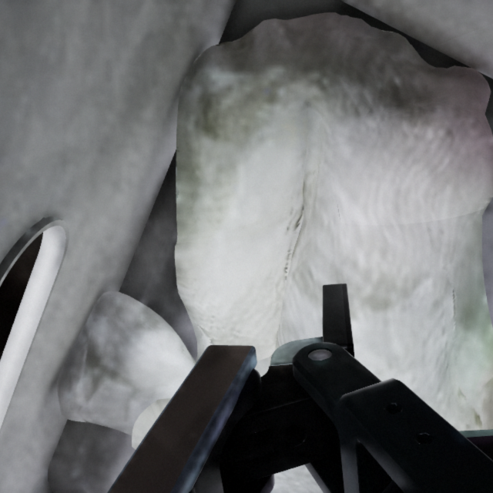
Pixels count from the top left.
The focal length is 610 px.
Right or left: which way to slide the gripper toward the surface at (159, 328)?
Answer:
The surface at (159, 328)? left.
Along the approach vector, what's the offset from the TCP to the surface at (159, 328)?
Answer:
4.6 centimeters from the fingertips.
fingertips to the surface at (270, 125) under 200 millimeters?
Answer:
Yes.
